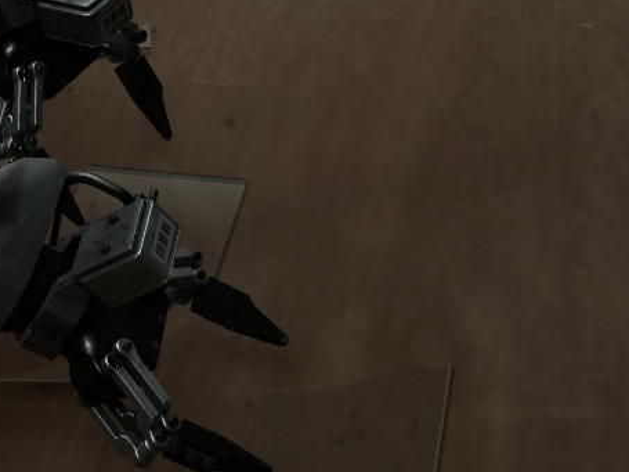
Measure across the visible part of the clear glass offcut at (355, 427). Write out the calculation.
True size ≈ 10.9 cm
Endpoints: (258, 416), (445, 438)
Size in the image = √((445 - 258)² + (438 - 416)²) = 188 px
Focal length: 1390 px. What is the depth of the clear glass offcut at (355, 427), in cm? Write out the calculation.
Depth = focal length × true size / size in the image = 1390 × 10.9 / 188 = 80.6 cm
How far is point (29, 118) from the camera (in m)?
0.860
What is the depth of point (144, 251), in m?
0.680
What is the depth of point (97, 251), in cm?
69.5
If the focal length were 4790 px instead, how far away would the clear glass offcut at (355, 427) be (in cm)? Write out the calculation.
Depth = focal length × true size / size in the image = 4790 × 10.9 / 188 = 277.7 cm
